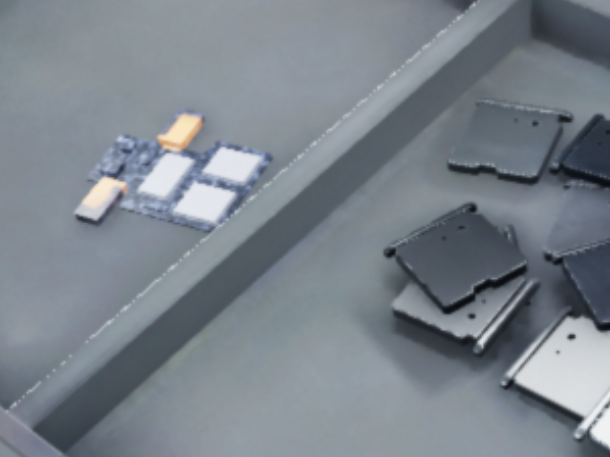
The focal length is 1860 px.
Report the depth value at the circuit board near (219, 180). (in centimetres)
The circuit board near (219, 180) sits about 75.8cm away.
In this image, which is closer: point (66, 223) or point (366, 433)?
Point (366, 433) is in front.
Estimate the distance from the camera to point (188, 394). (in centimetres)
Its depth is about 68.0cm.
Point (284, 345) or point (394, 11), farther from camera?
Point (394, 11), by depth.
Point (96, 84) is how far from the camera, in centimetres?
Looks like 81.7cm.
How far is point (415, 160) from me, looking through this camera, in centimetres?
75.0cm, roughly.
